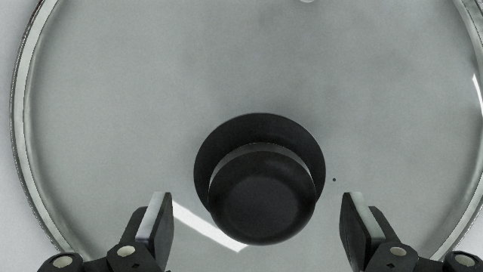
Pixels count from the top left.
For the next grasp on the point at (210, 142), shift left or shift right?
left
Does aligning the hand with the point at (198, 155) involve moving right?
nope
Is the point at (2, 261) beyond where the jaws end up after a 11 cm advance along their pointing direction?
nope
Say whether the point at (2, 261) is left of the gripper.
yep
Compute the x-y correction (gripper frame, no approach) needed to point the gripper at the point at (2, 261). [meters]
left by 0.148 / down by 0.064
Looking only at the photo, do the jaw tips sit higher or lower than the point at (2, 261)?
higher
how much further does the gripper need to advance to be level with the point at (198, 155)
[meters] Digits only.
0.008
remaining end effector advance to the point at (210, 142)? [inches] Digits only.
0.3
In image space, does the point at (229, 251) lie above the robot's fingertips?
nope
